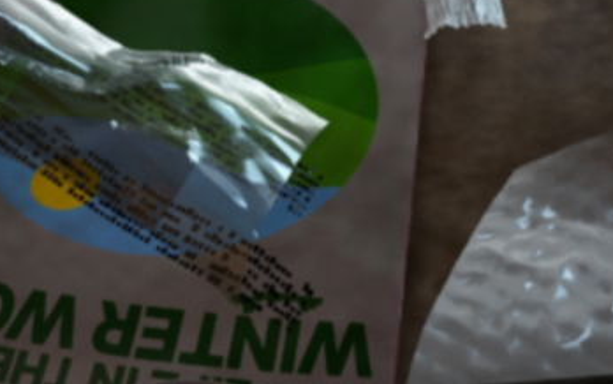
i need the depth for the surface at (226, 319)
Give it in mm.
333 mm
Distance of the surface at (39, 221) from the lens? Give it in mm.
355 mm
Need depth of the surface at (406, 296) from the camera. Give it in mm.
345 mm
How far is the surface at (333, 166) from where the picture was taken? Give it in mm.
371 mm
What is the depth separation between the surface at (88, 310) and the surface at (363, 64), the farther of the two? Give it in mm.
66 mm
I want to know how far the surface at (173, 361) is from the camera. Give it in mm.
324 mm
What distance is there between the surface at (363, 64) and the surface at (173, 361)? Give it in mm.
126 mm
